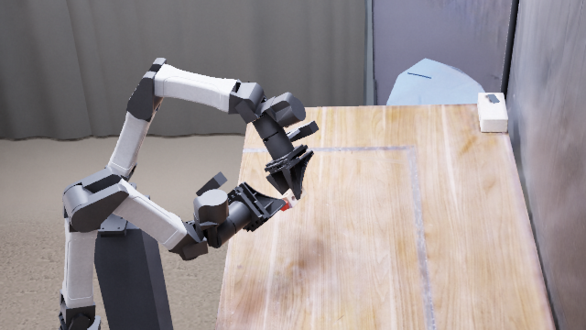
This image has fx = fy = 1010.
**Question:** Let me know the depth of the white box at (494, 105). Use feet. Round it.
**Answer:** I'd estimate 9 feet.

**Question:** Depth to pixel (35, 258), please. Use feet. Round it.
**Answer:** It's roughly 13 feet from the lens.

**Question:** What's the depth to pixel (310, 53), in feet? Round it.
**Answer:** I'd estimate 14 feet.

**Question:** how far away is pixel (189, 291) from the camera in this shot
Use feet. Round it.
**Answer:** That's 12 feet.

**Question:** Is pixel (529, 135) more distant from the camera than 21 feet?
**Answer:** No

**Question:** From the camera's viewpoint, is pixel (543, 316) closer in than pixel (433, 172)?
**Answer:** Yes

**Question:** What distance is pixel (456, 2) from the camera at, in feet? Round it.
**Answer:** Pixel (456, 2) sits about 13 feet away.

**Question:** dist pixel (189, 291) to the white box at (494, 105), in feet? Round it.
**Answer:** About 5 feet.

